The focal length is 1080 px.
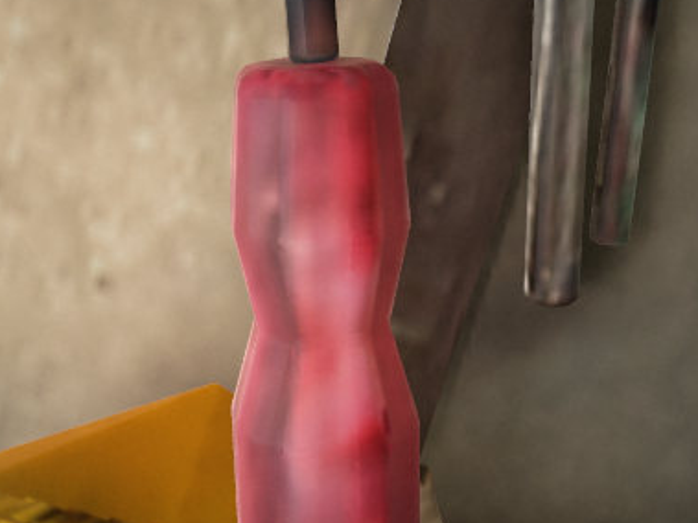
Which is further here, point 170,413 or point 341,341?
point 170,413

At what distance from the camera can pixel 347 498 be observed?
0.414ft

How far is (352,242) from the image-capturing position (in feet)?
0.388

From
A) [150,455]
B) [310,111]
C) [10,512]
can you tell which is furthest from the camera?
[150,455]

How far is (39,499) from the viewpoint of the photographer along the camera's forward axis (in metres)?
0.231

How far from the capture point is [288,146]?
0.379ft

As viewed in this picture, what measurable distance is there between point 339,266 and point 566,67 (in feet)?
0.474

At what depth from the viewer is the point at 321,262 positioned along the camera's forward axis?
119mm

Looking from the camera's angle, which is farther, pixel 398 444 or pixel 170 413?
pixel 170 413

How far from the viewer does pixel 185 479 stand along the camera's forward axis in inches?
9.78

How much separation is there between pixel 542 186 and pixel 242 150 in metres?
0.149

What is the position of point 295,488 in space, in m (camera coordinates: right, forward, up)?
(-0.006, 0.125, -0.026)

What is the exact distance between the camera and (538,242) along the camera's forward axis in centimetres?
26.1

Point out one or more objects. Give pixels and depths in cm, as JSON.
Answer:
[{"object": "red handled screwdriver", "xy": [330, 277], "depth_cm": 12.0}]

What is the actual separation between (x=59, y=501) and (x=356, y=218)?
143mm

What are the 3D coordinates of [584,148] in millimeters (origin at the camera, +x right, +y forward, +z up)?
(56, 256, 27)

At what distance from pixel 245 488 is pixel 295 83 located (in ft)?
0.161

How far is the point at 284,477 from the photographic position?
125 millimetres
